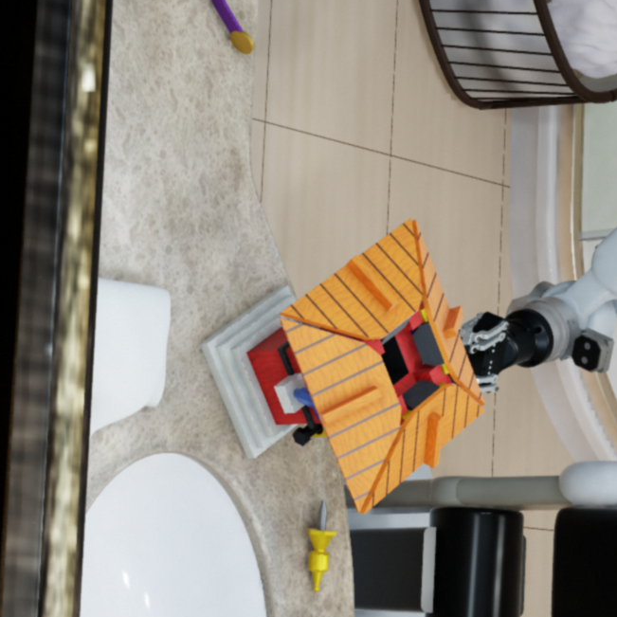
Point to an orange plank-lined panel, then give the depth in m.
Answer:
[438, 426], 2.334 m

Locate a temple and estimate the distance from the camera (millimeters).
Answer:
[352, 359], 2266 millimeters

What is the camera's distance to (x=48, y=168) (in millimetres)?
2096

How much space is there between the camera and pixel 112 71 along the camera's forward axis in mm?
2346

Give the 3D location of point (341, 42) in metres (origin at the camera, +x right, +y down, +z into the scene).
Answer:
(0.055, -0.444, 3.767)

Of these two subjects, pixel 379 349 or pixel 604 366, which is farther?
pixel 604 366

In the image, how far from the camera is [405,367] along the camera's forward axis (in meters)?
2.36

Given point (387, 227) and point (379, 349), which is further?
point (387, 227)

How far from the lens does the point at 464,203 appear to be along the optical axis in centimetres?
396.6

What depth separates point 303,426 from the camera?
251.2 cm

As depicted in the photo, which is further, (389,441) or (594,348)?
(594,348)

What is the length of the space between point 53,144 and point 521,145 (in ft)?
6.72

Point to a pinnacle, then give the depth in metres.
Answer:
(322, 565), 2.487 metres

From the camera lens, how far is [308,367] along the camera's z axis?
2.25 m

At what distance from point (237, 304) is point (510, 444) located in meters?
1.64

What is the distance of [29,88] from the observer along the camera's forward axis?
2.11 m

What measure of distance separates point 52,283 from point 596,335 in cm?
78.5

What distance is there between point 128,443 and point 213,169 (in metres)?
0.32

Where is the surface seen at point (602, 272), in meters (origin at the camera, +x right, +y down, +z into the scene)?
(0.346, -0.042, 2.656)

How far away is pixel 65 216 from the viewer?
2091 mm
